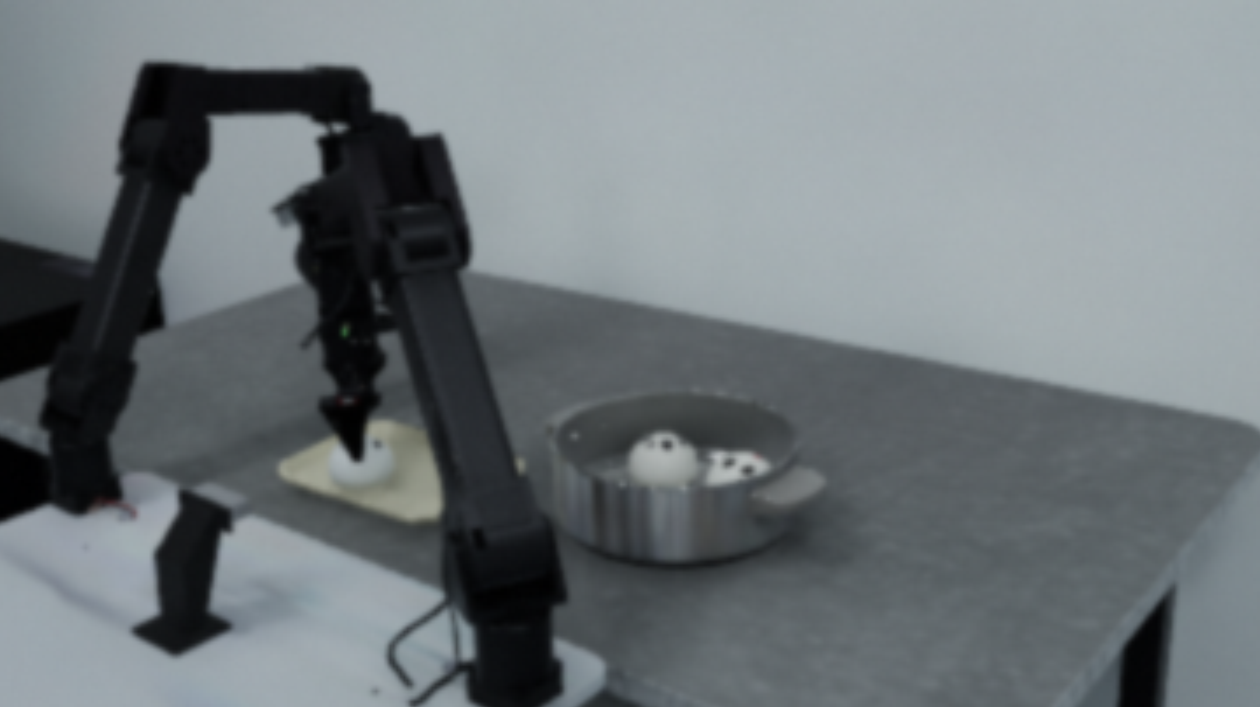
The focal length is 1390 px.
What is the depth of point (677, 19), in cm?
183.8
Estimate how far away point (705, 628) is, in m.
1.166
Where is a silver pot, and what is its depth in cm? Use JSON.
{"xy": [729, 425], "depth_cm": 144.6}
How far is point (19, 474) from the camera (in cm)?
264.0
